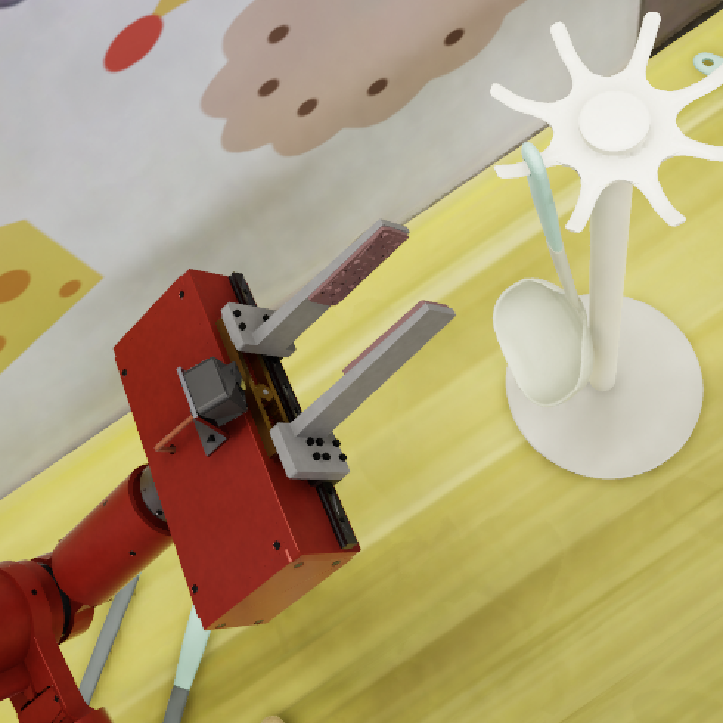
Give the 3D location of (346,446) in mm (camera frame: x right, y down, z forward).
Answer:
(-13, 65, 840)

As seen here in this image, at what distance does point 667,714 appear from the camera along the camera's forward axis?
0.75 meters

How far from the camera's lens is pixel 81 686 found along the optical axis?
0.82 metres

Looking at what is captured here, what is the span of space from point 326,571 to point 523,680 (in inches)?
12.42

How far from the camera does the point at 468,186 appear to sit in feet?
2.89

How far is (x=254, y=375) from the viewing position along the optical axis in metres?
0.53

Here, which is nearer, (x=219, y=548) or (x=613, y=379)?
(x=219, y=548)

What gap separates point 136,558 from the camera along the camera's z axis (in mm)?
568

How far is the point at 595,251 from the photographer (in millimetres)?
544

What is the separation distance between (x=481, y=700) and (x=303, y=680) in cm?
12.9

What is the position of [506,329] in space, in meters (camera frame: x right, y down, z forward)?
(0.099, -0.023, 0.727)

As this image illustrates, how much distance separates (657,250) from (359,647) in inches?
14.90

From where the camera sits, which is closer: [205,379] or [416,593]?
[205,379]

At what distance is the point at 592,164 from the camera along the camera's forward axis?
0.43m

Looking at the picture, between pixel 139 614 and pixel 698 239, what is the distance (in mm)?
524

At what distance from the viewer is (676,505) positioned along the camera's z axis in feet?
2.57

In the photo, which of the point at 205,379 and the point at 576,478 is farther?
the point at 576,478
